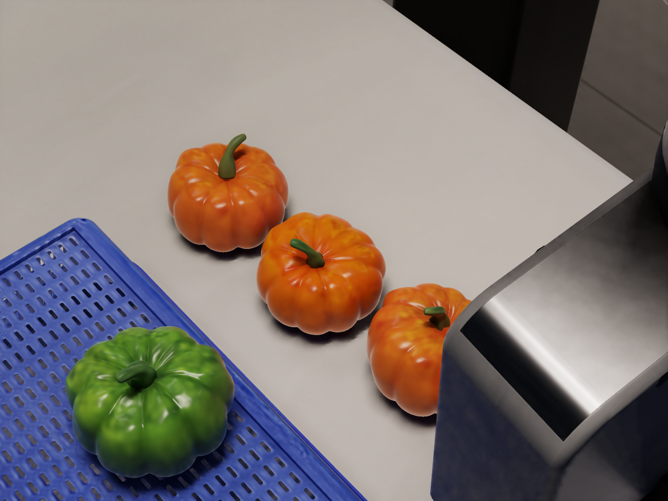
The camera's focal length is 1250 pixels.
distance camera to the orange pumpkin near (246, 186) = 83.2 cm
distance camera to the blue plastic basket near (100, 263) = 72.4 cm
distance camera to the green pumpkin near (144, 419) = 60.2 cm
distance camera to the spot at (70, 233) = 73.6 cm
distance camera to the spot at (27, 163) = 90.9 cm
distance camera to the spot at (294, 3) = 101.7 cm
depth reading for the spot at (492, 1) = 102.7 cm
